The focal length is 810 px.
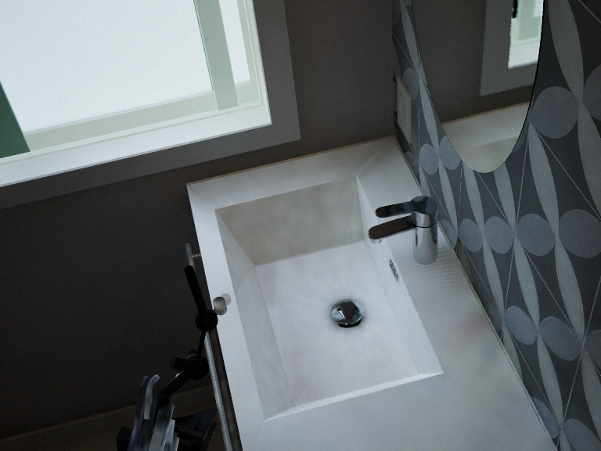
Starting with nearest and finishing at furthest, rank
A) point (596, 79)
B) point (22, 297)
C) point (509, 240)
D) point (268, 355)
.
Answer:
point (596, 79) → point (509, 240) → point (268, 355) → point (22, 297)

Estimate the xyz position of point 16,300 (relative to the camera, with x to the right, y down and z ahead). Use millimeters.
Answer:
(-695, 183, 1990)

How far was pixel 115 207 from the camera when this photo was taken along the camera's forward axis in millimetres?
1861

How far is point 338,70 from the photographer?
5.725 feet

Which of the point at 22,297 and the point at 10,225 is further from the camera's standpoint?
the point at 22,297

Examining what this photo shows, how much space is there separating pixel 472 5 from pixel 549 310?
467 millimetres

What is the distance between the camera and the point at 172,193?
6.144 feet

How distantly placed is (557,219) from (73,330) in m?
1.41

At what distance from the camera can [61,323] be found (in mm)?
2086

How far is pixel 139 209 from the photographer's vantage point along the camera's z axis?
6.174 ft

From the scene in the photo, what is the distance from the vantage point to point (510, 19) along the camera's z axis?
1076 mm

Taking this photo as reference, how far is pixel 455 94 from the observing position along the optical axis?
1.37 meters

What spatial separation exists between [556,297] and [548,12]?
41.5 cm

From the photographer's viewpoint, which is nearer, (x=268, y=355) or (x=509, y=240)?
(x=509, y=240)

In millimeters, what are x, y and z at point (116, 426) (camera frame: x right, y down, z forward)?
(-550, 602, 2436)

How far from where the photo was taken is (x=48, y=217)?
72.19 inches

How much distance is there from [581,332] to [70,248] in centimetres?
122.6
